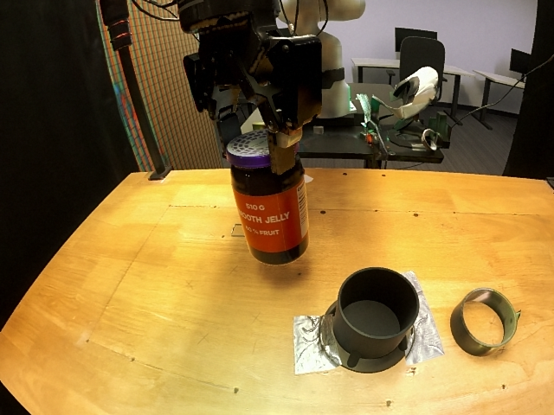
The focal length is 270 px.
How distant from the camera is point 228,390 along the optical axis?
22.8 centimetres

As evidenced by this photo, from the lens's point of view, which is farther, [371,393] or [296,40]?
[371,393]

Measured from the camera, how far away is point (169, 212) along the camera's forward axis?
1.611 feet

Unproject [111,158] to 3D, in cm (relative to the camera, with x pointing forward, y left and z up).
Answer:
(62.1, 44.7, 13.2)

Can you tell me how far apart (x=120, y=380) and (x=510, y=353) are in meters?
0.46

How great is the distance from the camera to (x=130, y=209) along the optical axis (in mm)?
516

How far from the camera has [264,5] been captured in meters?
0.14

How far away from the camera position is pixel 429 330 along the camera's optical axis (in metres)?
0.25

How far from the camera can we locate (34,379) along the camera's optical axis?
0.680 feet

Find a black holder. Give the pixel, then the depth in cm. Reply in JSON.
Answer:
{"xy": [392, 306], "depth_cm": 27.3}

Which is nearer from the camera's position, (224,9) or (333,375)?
(224,9)

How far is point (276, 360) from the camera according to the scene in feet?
0.83

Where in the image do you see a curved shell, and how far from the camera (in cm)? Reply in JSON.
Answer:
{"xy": [421, 88], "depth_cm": 57.7}

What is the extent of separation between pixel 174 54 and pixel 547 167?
157.7cm

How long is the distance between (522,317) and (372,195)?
1.067 ft

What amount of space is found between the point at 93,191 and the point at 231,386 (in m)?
0.57

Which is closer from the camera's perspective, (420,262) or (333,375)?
(333,375)

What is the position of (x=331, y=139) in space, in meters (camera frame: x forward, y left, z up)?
(0.716, -0.152, 0.188)

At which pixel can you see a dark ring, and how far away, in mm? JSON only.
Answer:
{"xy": [502, 303], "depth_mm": 232}

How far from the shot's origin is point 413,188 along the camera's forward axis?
0.47 m
